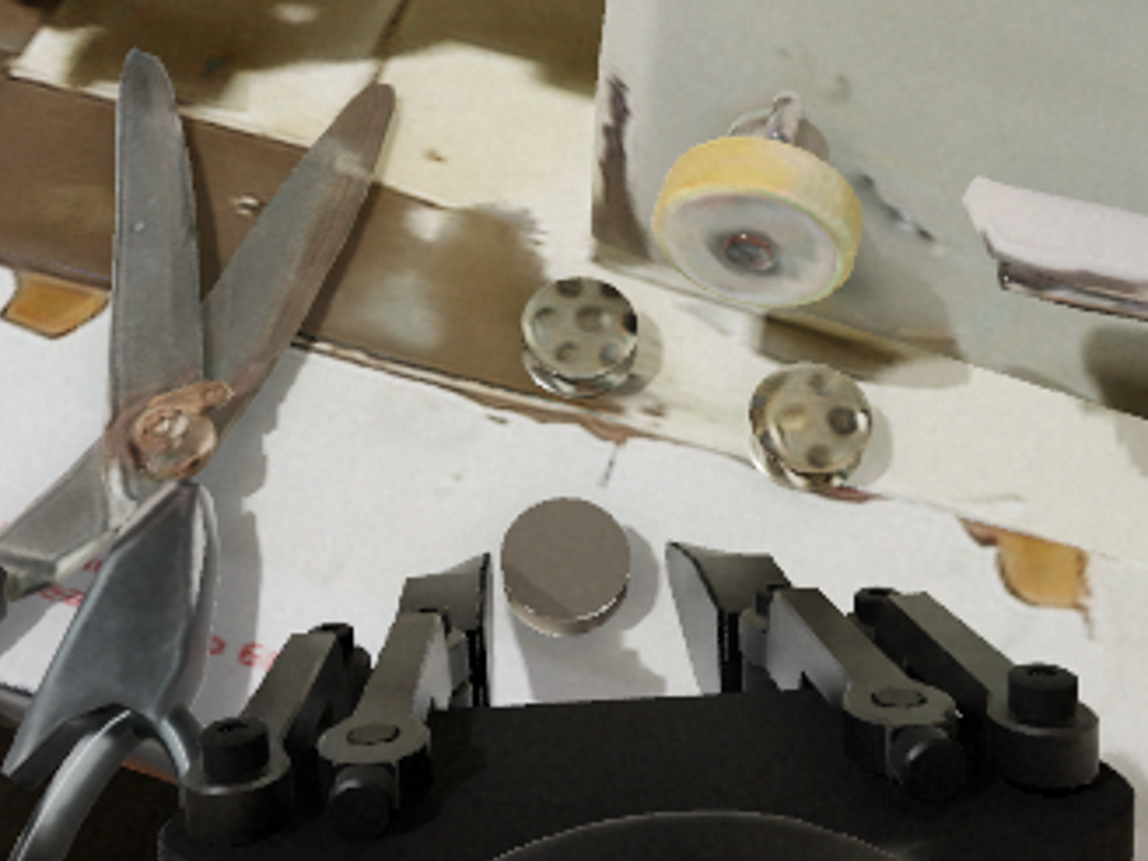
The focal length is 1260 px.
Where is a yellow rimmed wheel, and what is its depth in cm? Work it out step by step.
Location: (750, 225)
Edge pixels: (658, 196), (856, 246)
Apparent size = sqrt((856 - 658)^2 + (246 - 196)^2) = 204 px
Real size: about 3.5 cm
Distance from the camera = focal length * real size / apparent size = 1260 * 3.5 / 204 = 21.6 cm
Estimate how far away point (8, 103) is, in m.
0.307
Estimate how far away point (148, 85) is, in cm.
30.4
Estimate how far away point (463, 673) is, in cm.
16.8
